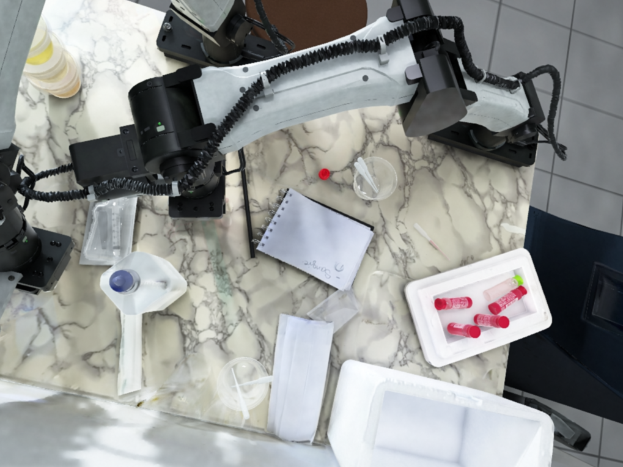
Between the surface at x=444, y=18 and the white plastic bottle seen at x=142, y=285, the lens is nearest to the surface at x=444, y=18.
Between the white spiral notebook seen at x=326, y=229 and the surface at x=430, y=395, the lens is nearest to the surface at x=430, y=395.
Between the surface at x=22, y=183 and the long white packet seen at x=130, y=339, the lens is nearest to the surface at x=22, y=183.
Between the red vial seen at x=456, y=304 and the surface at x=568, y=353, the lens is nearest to the red vial seen at x=456, y=304.
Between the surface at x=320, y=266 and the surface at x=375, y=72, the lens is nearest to the surface at x=375, y=72.
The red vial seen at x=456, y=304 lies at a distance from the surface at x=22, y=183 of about 58.2 cm.
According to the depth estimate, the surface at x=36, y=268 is 44.1 cm from the camera.
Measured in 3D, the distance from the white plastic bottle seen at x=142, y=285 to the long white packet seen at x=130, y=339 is 19.2 cm.
